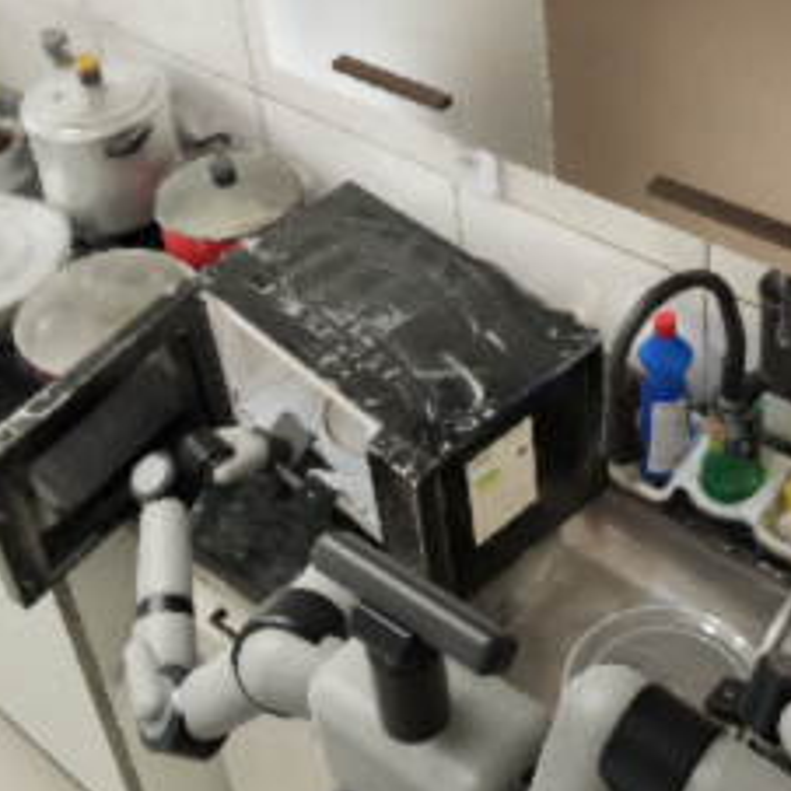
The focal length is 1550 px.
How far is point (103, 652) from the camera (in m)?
2.200
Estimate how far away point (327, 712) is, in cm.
125.9
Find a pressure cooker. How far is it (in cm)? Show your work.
Pixel: (110, 173)
Edge pixels: (84, 56), (119, 233)
Apparent size = sqrt((119 - 84)^2 + (233 - 56)^2) = 180 px
Physical size ≈ 28.0 cm
Depth = focal length * physical size / apparent size = 1550 * 28.0 / 180 = 241.1 cm
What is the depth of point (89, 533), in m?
1.991
